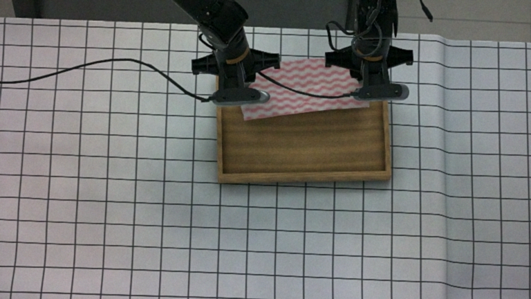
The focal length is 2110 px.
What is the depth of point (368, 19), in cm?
329.2
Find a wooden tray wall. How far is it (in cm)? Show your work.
Position in the image: (273, 176)
Edge pixels: (217, 178), (391, 175)
Apparent span = √((391 − 217)² + (178 − 175)²) = 174 px
Real span ≈ 29.0 cm
Depth = focal length × real span / apparent span = 2110 × 29.0 / 174 = 351.7 cm
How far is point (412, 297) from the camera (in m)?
3.48
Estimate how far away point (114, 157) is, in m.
3.56
